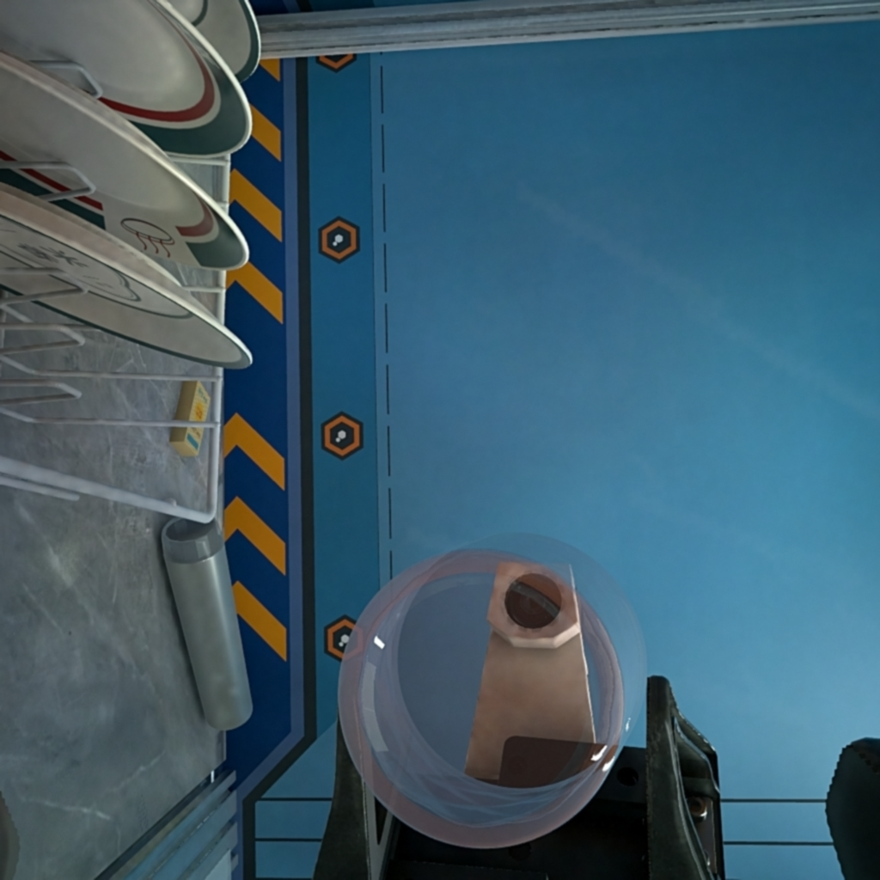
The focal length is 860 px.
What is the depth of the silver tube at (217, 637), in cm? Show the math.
Actual span: about 4.2 cm
Endpoints: (187, 645), (239, 632)
Span in the image = sqrt((239 - 187)^2 + (645 - 632)^2) = 54 px
Distance = focal length * actual span / span in the image = 860 * 4.2 / 54 = 66.9 cm
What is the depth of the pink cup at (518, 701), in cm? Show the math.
Actual span: about 6.1 cm
Endpoints: (360, 613), (617, 756)
Span in the image = sqrt((617 - 360)^2 + (756 - 613)^2) = 294 px
Distance = focal length * actual span / span in the image = 860 * 6.1 / 294 = 17.8 cm
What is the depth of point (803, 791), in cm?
78.0
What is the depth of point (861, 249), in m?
0.805
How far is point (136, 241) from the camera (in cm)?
44.0
